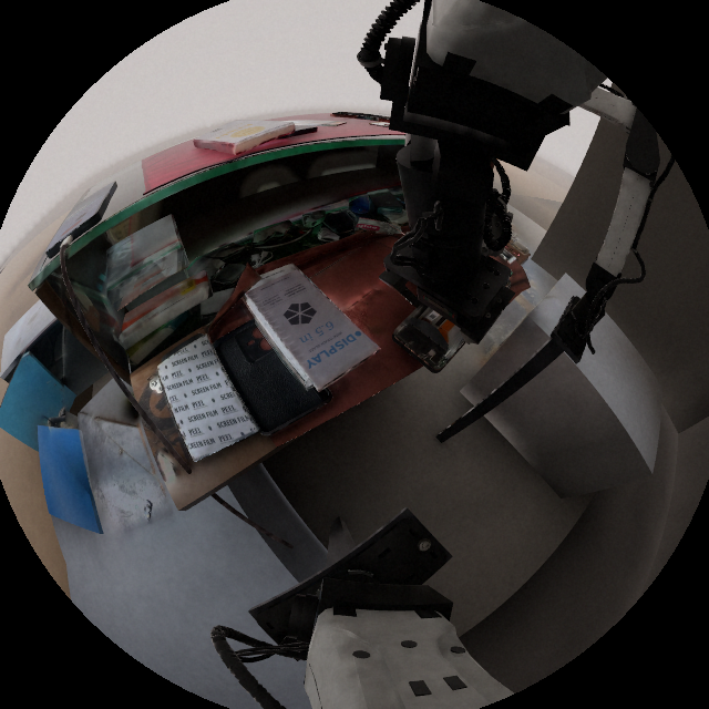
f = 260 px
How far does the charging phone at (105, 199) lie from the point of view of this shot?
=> 16.1 cm.
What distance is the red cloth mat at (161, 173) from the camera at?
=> 20.1 cm.
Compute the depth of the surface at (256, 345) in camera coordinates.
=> 32.1 cm.
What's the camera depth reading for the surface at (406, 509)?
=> 23.3 cm.
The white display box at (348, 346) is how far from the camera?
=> 29.0 cm.
